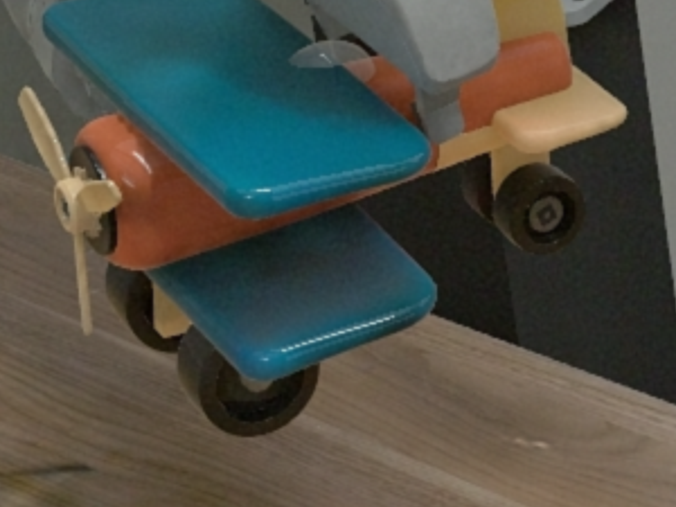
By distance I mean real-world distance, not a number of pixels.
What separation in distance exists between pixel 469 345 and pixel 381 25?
33.8cm

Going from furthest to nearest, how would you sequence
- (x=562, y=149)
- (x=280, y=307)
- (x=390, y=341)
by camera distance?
(x=562, y=149) > (x=390, y=341) > (x=280, y=307)

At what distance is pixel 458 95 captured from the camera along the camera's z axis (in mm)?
1785

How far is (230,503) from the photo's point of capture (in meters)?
1.954

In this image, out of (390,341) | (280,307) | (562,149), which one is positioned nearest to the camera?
(280,307)

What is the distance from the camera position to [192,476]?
1.981m

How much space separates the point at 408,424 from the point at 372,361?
0.070 metres

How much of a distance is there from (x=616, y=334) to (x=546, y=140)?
0.701 meters

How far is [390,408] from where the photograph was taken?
2008 millimetres

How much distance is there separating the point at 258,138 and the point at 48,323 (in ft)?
1.451

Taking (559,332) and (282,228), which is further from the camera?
(559,332)

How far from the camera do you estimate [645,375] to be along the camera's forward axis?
2529 mm

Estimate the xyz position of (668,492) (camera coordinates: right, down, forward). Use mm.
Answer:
(158, 114, 1901)

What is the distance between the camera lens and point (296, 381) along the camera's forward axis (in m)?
1.804

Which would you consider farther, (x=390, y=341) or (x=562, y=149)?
(x=562, y=149)

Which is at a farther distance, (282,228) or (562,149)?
(562,149)

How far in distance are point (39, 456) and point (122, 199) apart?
0.298m

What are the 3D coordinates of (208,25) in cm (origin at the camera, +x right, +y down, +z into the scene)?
(-6.0, -10.6, 184.6)

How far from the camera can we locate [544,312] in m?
2.443

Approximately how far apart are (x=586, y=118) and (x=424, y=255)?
0.650m

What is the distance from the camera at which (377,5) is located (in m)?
1.746

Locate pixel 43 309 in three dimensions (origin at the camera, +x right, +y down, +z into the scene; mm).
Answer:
(-160, 31, 2157)

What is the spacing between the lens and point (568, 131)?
1.812m
